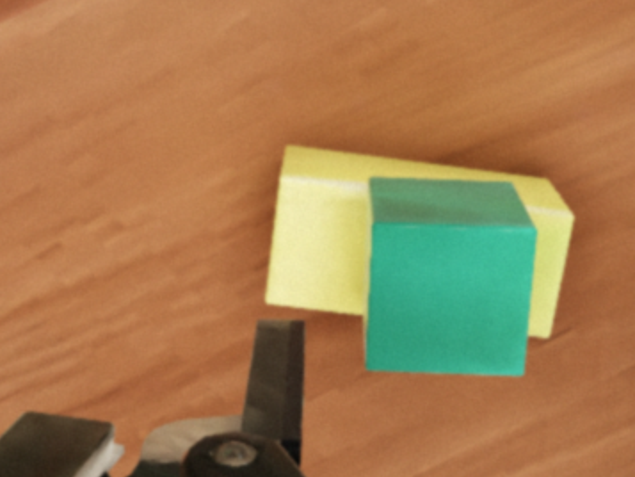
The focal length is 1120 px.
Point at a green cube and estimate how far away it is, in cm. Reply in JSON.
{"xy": [452, 291], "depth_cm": 19.9}
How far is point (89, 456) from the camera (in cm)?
11.2
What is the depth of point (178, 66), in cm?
24.7
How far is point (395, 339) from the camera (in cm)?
20.2
